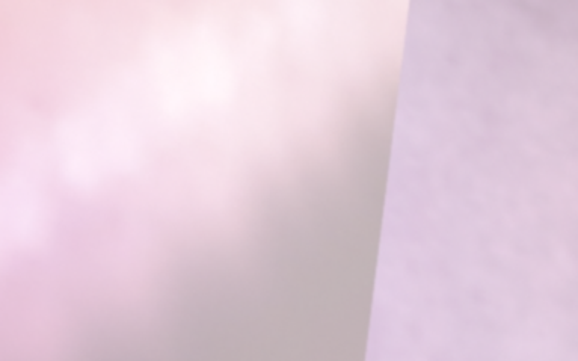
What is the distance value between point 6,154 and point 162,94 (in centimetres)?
2.0

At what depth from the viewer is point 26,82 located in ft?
0.90

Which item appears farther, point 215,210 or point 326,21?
point 326,21

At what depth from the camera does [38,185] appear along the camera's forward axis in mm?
266

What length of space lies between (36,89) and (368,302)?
0.04 metres

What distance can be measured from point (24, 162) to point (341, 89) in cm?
4.0

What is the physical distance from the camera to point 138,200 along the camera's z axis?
0.886ft

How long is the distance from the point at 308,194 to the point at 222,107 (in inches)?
0.48

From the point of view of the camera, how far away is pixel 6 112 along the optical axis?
0.885 feet

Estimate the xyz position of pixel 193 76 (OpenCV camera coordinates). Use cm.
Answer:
(-0.9, -1.0, 28.4)

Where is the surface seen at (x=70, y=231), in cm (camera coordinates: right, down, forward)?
(-2.0, 0.5, 26.4)

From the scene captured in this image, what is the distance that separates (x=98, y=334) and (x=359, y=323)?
28 mm

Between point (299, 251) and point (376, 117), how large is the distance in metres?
0.02

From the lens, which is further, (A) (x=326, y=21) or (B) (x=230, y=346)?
(A) (x=326, y=21)

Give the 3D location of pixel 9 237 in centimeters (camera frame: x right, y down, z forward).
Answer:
(-2.5, 0.5, 26.0)

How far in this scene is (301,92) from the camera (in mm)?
289

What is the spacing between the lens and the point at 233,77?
28.6cm

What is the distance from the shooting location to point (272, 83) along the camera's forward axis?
28.8cm

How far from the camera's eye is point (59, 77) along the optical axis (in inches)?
10.85

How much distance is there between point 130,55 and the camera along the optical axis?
282 millimetres
